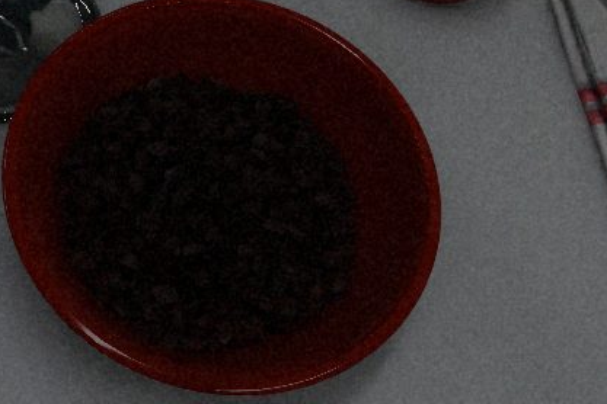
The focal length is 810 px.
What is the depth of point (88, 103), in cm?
32.9
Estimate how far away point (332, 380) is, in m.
0.319
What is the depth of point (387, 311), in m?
0.282
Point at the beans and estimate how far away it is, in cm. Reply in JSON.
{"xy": [198, 227], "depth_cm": 30.4}
